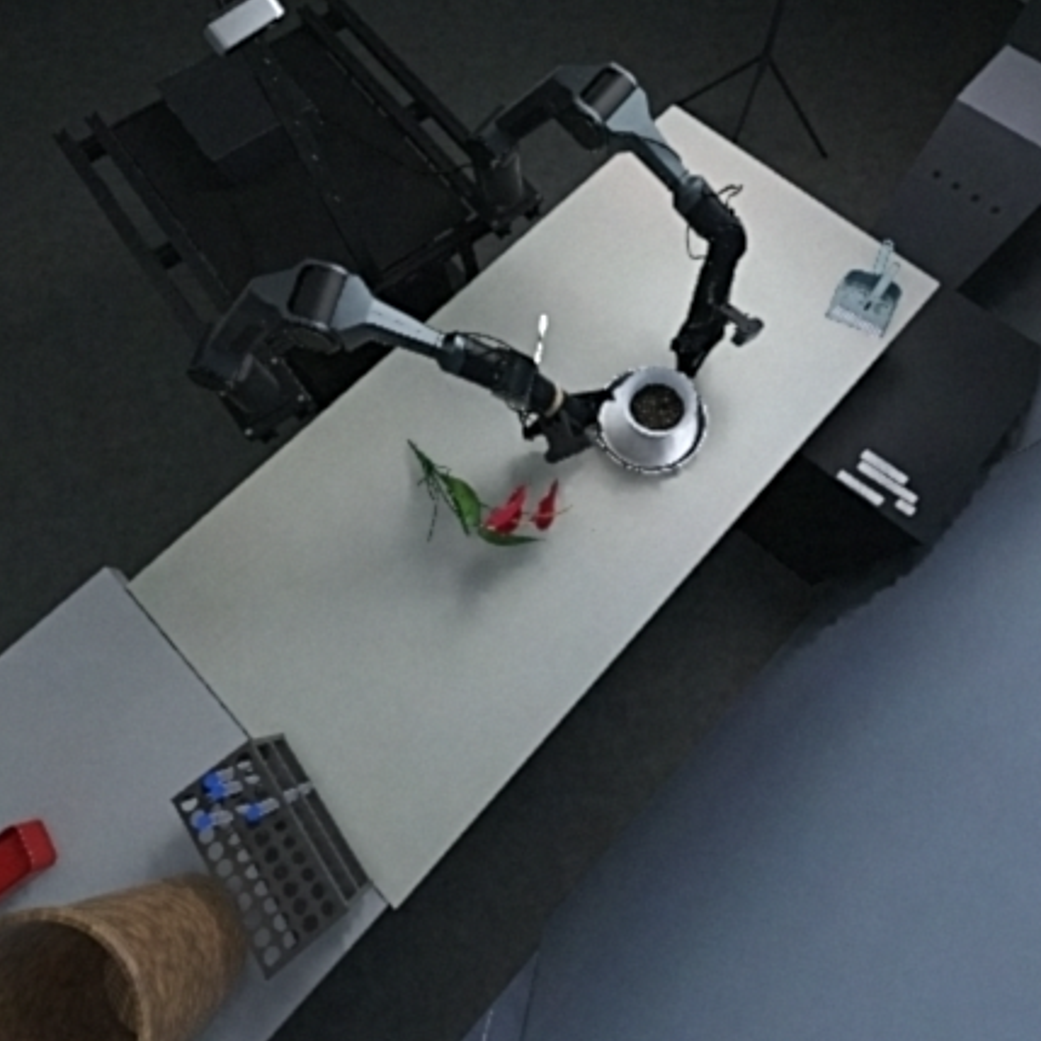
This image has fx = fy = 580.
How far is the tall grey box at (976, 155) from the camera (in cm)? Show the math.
True size ≈ 27.1 cm
Edges: (939, 124), (1036, 205)
Apparent size = √((1036 - 939)² + (205 - 124)²) = 126 px
Depth = focal length × true size / apparent size = 580 × 27.1 / 126 = 124.7 cm
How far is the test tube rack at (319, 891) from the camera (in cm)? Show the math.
True size ≈ 26.5 cm
Edges: (218, 762), (321, 934)
Apparent size = √((321 - 218)² + (934 - 762)²) = 200 px
Depth = focal length × true size / apparent size = 580 × 26.5 / 200 = 76.8 cm
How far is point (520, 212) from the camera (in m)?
1.13
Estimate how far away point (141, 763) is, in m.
0.86
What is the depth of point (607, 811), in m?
1.51
